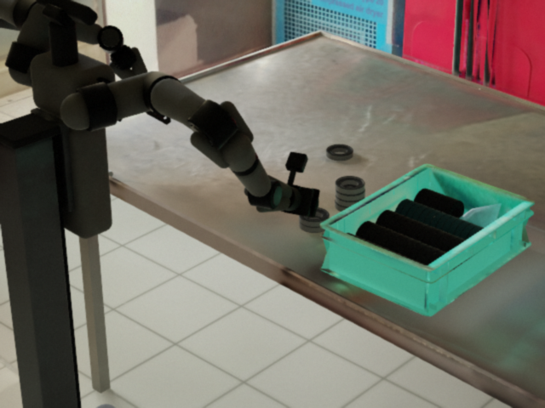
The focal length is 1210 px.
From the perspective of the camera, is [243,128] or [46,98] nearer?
[243,128]

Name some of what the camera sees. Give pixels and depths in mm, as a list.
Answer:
- green crate (429, 282): 2557 mm
- dark grey ring (352, 191): 3003 mm

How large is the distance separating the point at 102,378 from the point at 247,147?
1.559m

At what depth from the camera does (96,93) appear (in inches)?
101.51

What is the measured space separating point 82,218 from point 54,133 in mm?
223

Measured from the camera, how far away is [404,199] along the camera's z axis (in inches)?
114.81

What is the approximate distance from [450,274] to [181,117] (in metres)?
0.679

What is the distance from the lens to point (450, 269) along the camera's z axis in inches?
102.40

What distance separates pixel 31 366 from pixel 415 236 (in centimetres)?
96.5

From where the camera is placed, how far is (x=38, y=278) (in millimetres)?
2787

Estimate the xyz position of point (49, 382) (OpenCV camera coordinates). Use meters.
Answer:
(-0.536, 0.432, 2.924)

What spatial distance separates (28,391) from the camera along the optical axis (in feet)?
9.740

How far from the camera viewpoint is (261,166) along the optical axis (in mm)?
2583

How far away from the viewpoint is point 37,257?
2.764 metres

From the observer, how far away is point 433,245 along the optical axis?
2.752m

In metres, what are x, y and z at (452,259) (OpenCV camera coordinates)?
(0.391, 0.121, 2.638)

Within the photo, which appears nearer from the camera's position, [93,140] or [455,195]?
[93,140]
